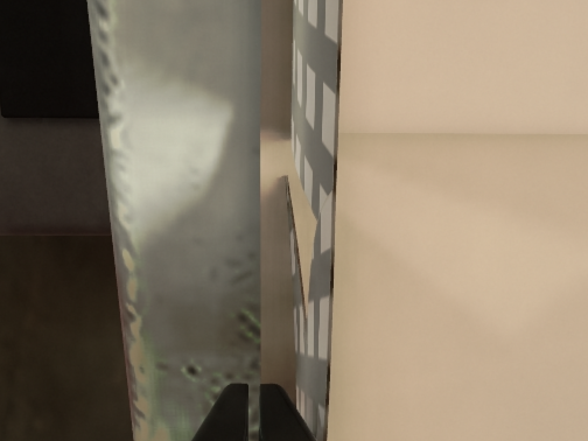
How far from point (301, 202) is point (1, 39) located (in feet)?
2.30

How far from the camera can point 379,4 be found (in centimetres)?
14.6

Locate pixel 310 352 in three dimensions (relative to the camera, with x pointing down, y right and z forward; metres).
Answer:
(0.019, 0.002, 0.113)

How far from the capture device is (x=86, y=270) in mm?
1077

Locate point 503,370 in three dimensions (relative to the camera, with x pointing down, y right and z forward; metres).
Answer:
(0.027, 0.038, 0.147)

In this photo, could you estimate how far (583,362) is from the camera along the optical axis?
14.9 cm

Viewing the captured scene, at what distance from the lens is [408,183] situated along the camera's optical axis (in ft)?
0.50

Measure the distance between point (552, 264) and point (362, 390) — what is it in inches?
1.67

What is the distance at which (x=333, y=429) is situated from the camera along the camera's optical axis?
0.14m

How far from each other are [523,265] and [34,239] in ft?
3.23

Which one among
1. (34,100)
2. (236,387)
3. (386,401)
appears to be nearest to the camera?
(236,387)

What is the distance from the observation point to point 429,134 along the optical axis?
0.15m

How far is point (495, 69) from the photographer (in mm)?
152

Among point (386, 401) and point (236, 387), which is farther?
point (386, 401)

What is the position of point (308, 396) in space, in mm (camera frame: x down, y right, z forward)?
(25, 2, 115)

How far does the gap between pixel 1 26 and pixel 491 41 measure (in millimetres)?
708

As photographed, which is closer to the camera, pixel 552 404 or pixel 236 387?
pixel 236 387

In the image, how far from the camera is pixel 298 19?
5.03 inches

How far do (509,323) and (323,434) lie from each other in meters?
0.06

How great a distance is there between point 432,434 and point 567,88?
0.07 m

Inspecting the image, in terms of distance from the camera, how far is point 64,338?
110.9 cm

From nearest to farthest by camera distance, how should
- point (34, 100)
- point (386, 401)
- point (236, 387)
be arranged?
1. point (236, 387)
2. point (386, 401)
3. point (34, 100)
